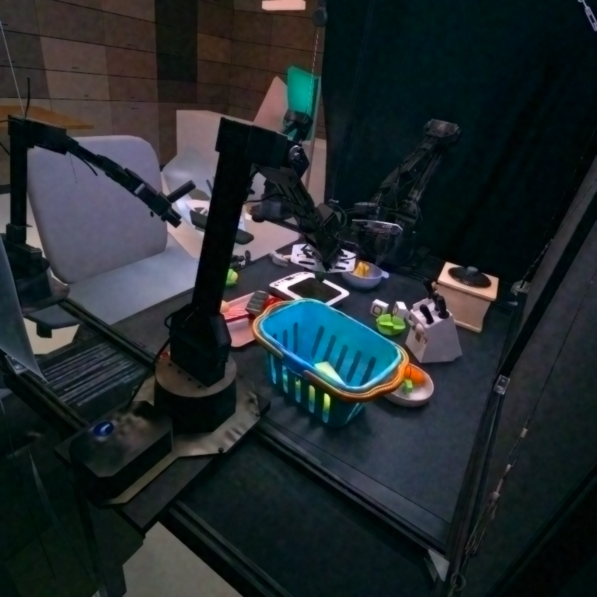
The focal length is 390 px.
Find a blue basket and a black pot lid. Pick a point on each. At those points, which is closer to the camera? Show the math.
Blue basket: pixel (344, 409), depth ≈ 63.9 cm
Black pot lid: pixel (476, 281), depth ≈ 103.3 cm
Compare the depths: 63.9 < 103.3
Answer: blue basket
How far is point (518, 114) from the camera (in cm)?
113.6
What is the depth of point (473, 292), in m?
1.005
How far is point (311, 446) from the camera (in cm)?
64.9
